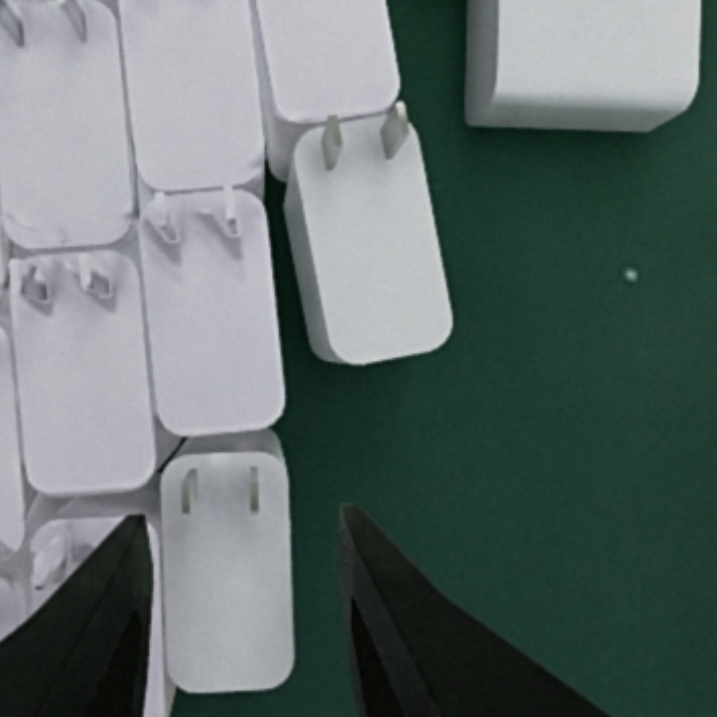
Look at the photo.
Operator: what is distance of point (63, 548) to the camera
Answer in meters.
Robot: The camera is 0.133 m from point (63, 548).
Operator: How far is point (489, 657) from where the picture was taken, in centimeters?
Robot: Roughly 6.8 cm from the viewpoint.
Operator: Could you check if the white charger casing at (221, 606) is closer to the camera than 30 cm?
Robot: yes
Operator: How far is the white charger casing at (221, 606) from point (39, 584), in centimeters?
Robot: Approximately 3.8 cm.
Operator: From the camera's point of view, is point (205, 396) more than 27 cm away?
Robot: no
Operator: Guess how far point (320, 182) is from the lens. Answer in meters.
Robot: I'd estimate 0.143 m.
